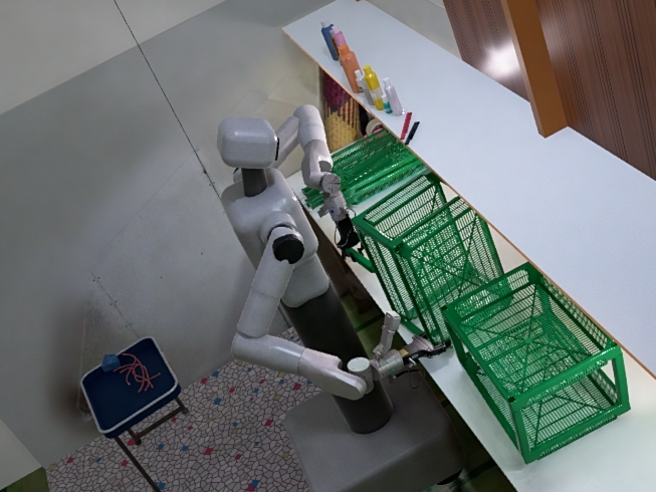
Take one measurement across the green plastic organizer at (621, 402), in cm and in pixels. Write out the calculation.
Real span ≈ 44.2 cm
Edge pixels: (498, 277), (583, 436)
Span in the image = √((583 − 498)² + (436 − 277)²) = 180 px
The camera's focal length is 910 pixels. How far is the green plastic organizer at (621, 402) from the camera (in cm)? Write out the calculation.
Depth = focal length × real span ÷ span in the image = 910 × 44.2 ÷ 180 = 223.5 cm
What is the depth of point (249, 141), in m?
2.455
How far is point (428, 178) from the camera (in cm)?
252.6
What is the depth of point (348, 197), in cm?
322.5
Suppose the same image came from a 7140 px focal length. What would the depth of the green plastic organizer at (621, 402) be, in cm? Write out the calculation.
Depth = focal length × real span ÷ span in the image = 7140 × 44.2 ÷ 180 = 1753.3 cm
